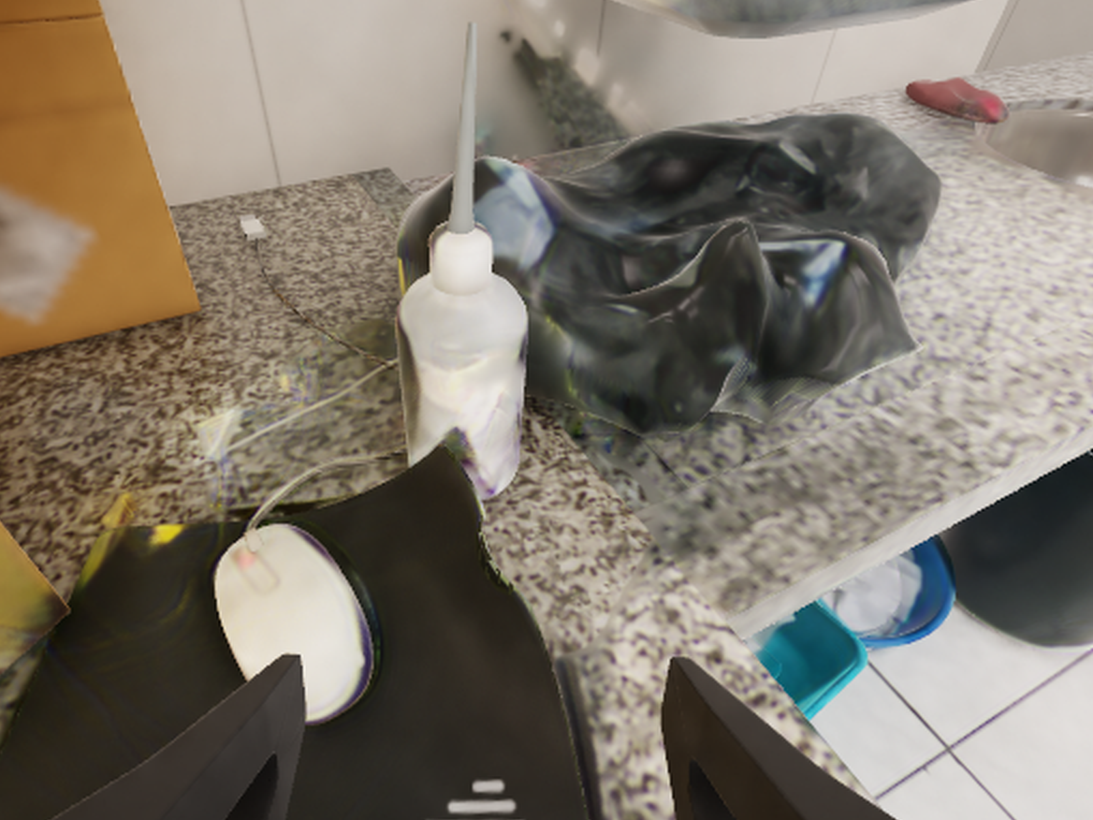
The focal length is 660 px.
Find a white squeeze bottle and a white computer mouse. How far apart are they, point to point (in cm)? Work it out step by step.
White squeeze bottle: pixel (464, 387), depth ≈ 27.5 cm
White computer mouse: pixel (303, 591), depth ≈ 25.6 cm
Difference in the image plane ≈ 10.1 cm
Depth difference = 27.5 - 25.6 = 1.9 cm
Straight-line distance = √(difference in the image plane² + depth difference²) = √(10.1² + 1.9²) = 10.3 cm
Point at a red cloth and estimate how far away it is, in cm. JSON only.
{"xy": [930, 93], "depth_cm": 80.5}
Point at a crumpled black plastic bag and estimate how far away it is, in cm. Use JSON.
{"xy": [681, 310], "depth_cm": 31.0}
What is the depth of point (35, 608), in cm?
26.6
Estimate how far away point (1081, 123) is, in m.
0.863
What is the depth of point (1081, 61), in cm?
98.1
